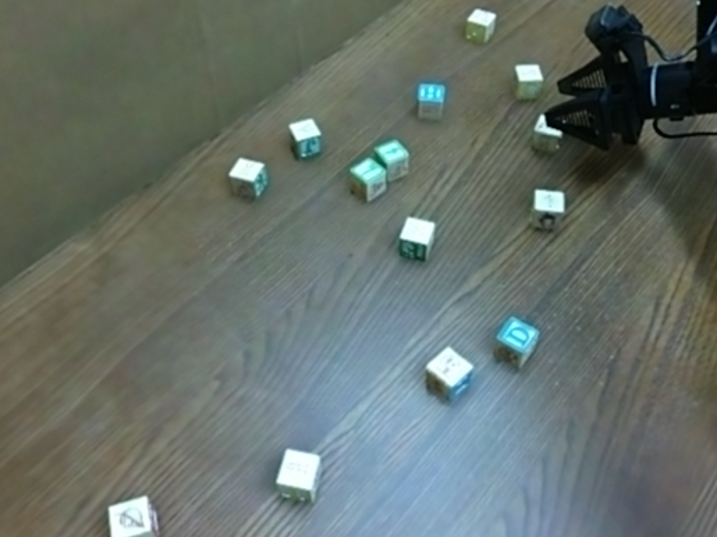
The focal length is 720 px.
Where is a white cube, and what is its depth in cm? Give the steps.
Position in the image: (304, 487)
Edge pixels: (294, 499), (304, 453)
Span in the image = √((304 − 294)² + (499 − 453)²) = 47 px
Physical span ≈ 3.9 cm
Depth = focal length × physical span / span in the image = 720 × 3.9 / 47 = 59.7 cm
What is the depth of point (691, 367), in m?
0.680
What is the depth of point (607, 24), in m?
0.726
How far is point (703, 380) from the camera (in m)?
0.671
